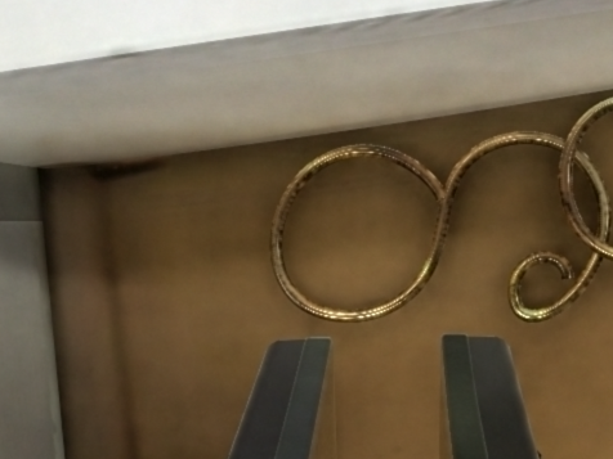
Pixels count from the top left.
Estimate depth: point [544, 165]. Answer: Roughly 0.174 m.
distance camera point [213, 293] Answer: About 0.176 m.
How far is the metal hook seen at [455, 180] from where the picture was taken? Answer: About 0.172 m from the camera.
What's the z-distance of point [113, 395] from the camera? Answer: About 0.171 m from the camera.
What's the depth to point [85, 287]? Answer: It's 0.173 m away.
Is it the case that point [455, 423] is closer to the camera than point [508, 145]? Answer: Yes
How much distance lies between point [455, 423] and the metal hook seen at [455, 180], point to point? Answer: roughly 0.104 m
